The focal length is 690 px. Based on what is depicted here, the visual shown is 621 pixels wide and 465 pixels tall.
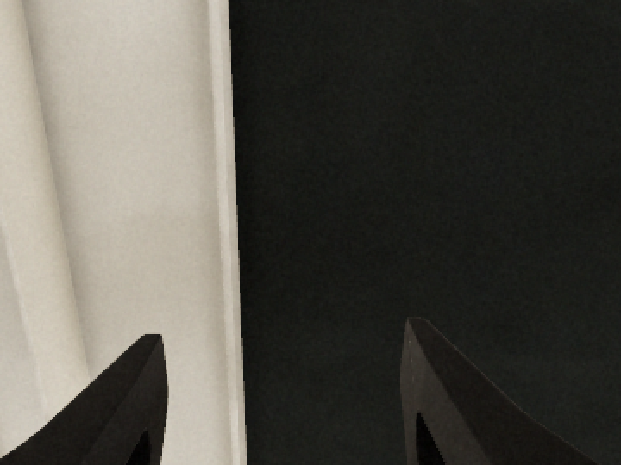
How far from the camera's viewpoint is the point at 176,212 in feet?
0.732

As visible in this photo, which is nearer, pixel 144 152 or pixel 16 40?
pixel 16 40

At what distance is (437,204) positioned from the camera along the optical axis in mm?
227

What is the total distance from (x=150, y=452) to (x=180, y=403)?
0.550 feet

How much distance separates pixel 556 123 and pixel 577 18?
1.29 inches

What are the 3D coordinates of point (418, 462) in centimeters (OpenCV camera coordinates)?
(1.6, 3.3, 10.2)

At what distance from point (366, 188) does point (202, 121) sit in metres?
0.056

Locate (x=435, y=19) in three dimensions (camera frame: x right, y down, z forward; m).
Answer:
(0.036, -0.061, 0.194)

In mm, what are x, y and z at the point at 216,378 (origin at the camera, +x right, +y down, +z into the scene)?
(-35, 53, 261)

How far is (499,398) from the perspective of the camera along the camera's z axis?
0.082 meters

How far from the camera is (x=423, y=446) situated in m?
0.102

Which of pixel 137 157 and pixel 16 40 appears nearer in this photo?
pixel 16 40

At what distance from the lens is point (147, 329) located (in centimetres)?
24.8

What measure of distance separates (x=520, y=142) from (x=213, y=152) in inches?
3.77

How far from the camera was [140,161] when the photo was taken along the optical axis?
0.699 ft

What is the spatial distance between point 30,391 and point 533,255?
188mm

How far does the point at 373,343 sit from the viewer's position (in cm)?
25.7

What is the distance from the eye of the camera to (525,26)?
0.196m

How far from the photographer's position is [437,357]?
9.4 centimetres

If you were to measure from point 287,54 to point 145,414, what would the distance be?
0.126 metres
